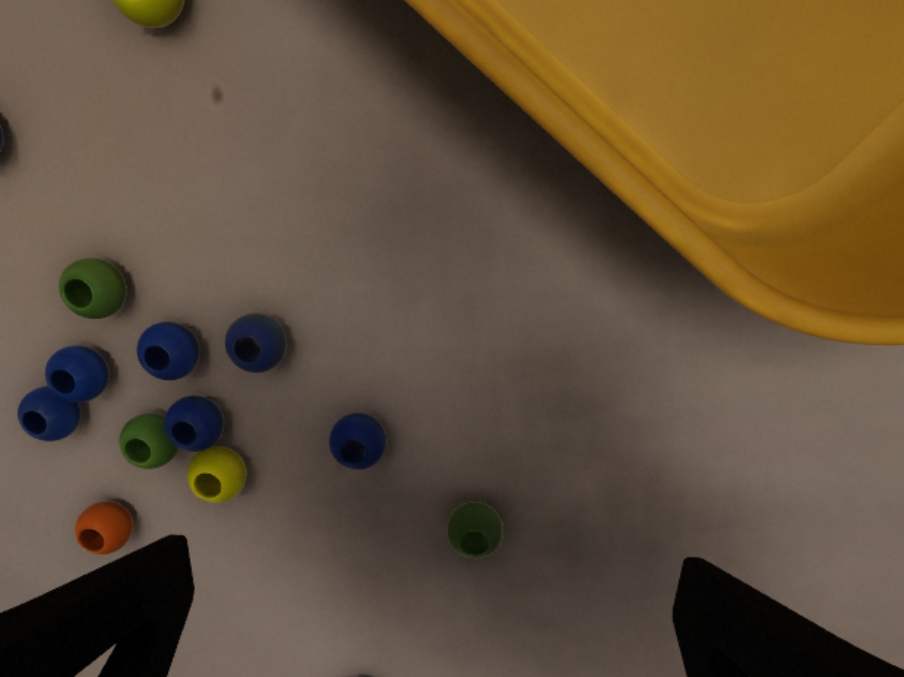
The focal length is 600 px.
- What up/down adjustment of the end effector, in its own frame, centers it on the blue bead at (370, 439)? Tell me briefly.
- Go 0.6 inches down.
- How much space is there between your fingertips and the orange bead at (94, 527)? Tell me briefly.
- Estimated at 6.0 inches.
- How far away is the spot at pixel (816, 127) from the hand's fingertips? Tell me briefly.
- I'd put it at 6.1 inches.
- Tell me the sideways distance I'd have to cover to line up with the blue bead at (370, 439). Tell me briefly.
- It's 0.8 inches left.
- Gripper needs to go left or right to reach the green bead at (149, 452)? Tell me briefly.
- Left, I think.
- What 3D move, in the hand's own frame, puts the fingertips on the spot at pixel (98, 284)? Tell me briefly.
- Move 4.1 inches left, 1.2 inches up and 3.3 inches forward.
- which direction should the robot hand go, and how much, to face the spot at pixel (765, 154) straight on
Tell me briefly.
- Adjust 3.5 inches right and 2.7 inches up.
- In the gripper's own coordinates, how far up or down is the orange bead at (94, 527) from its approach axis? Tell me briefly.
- Go 2.1 inches down.
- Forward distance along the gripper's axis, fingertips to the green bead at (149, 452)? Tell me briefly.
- Looks like 3.4 inches.
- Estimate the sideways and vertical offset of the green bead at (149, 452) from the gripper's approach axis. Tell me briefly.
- Go 3.9 inches left and 1.1 inches down.
